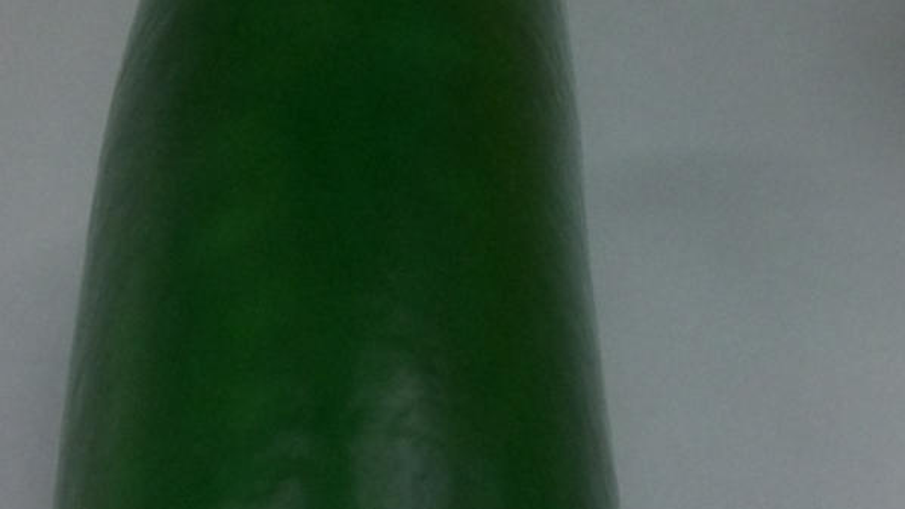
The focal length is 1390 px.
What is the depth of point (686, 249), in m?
0.192
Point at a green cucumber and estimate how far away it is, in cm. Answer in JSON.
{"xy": [274, 255], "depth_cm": 9.6}
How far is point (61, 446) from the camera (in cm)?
11.1
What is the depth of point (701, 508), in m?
0.177
